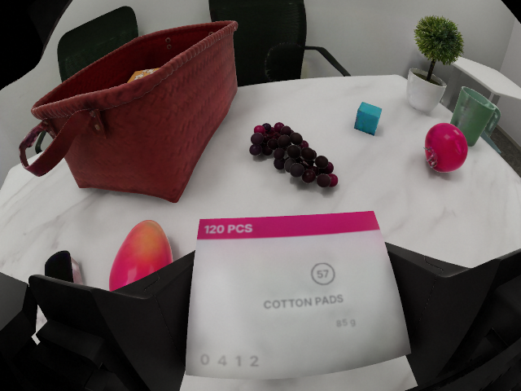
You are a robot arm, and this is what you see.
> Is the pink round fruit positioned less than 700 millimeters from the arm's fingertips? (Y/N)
Y
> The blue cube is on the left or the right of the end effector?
right
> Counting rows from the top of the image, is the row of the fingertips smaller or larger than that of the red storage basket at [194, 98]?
larger
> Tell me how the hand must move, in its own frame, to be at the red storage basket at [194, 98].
107 millimeters to the left, then 105 millimeters up, then 219 millimeters forward
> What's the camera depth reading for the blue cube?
367 millimeters
